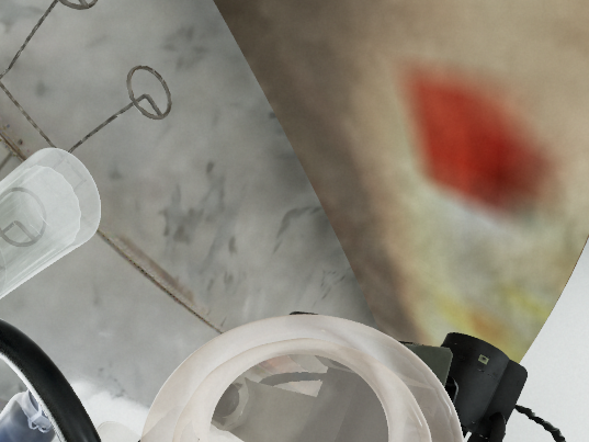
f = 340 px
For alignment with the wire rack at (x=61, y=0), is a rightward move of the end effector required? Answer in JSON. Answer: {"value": false}
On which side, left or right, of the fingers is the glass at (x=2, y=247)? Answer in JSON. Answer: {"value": "left"}
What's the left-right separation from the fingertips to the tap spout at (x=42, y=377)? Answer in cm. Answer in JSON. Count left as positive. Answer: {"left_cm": 11.9}
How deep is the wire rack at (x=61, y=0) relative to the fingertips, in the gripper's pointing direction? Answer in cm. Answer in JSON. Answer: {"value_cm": 8.4}
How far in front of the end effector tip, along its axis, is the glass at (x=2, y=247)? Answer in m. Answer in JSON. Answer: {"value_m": 0.054}
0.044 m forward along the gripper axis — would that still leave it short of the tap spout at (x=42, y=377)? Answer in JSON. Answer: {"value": false}
